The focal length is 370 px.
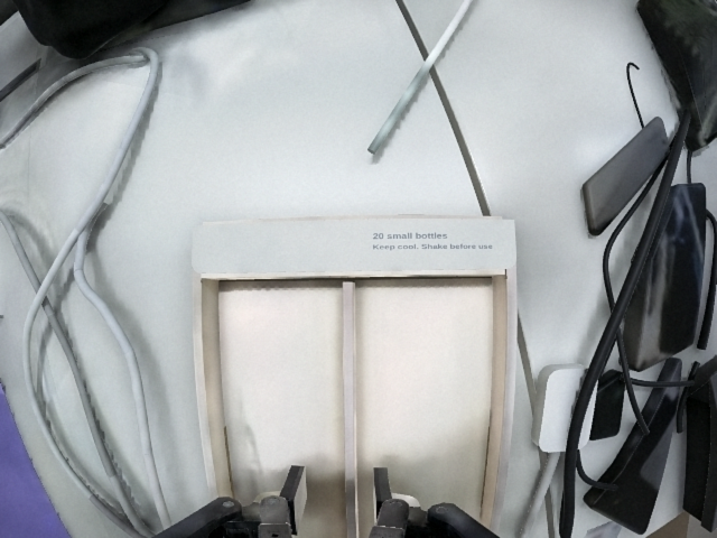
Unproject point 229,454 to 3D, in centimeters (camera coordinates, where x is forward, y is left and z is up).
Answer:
(21.3, 8.5, -12.2)

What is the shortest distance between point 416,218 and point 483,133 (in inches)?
3.32

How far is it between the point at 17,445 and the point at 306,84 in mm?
415

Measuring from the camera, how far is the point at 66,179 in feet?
0.763

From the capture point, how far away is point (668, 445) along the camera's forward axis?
18.7 centimetres

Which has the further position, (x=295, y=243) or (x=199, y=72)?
(x=199, y=72)

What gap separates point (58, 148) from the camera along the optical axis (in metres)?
0.235

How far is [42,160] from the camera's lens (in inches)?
9.27

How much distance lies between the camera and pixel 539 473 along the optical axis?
20.7 cm

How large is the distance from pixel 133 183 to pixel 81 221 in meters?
0.048

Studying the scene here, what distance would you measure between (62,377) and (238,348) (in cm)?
16.9

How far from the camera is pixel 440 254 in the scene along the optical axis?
19.1cm

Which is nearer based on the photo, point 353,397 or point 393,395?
point 353,397

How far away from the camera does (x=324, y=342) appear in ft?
0.708

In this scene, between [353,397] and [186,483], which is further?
[186,483]

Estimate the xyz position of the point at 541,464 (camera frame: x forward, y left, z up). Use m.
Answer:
(0.218, -0.131, -0.140)

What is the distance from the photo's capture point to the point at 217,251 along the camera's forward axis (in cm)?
19.5
